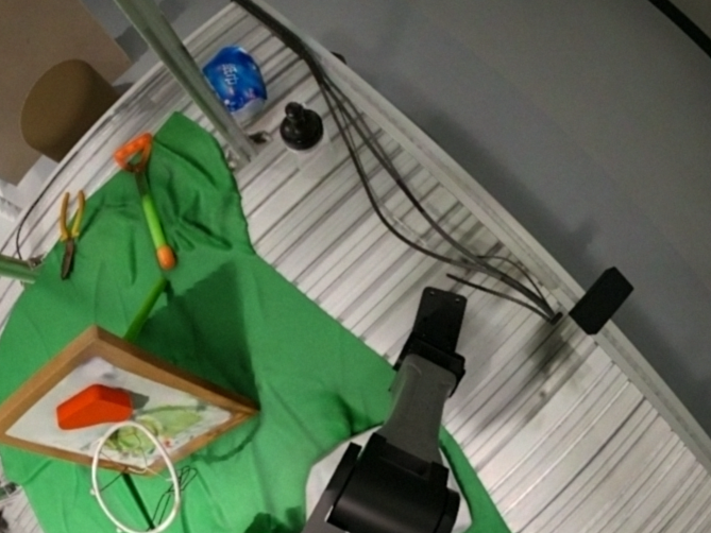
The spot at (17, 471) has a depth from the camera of 67.3 centimeters.
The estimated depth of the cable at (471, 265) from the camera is 54.1 centimeters.
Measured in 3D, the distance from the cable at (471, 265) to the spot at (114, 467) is 61.0 centimeters.
